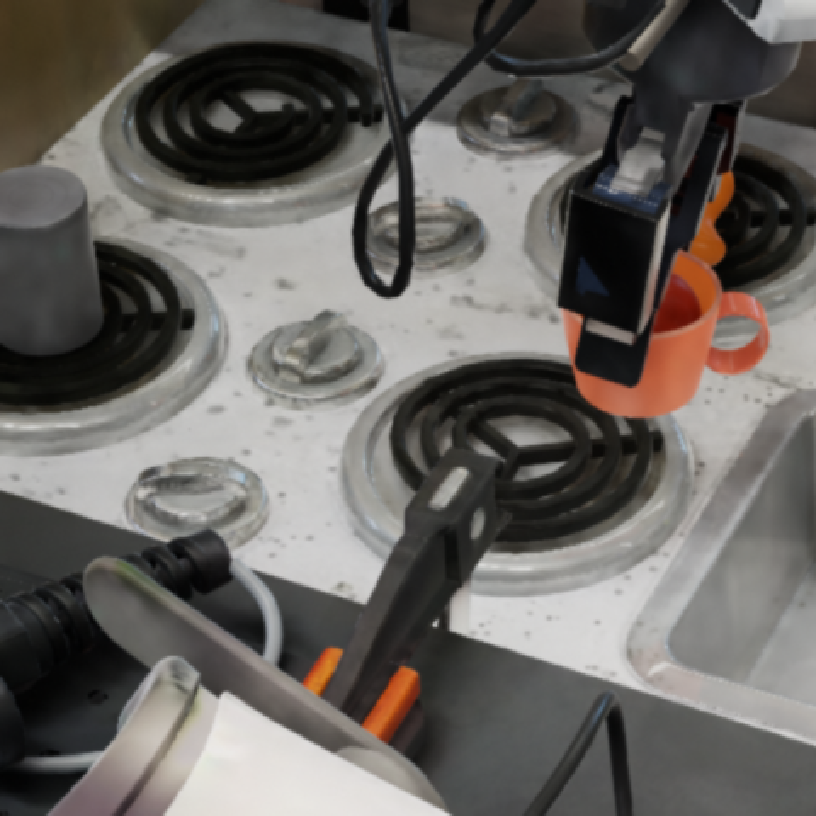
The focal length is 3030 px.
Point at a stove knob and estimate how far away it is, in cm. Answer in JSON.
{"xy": [198, 505], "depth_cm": 112.2}
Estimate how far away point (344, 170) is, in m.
1.295
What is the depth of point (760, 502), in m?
1.153
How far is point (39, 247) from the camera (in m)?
1.150
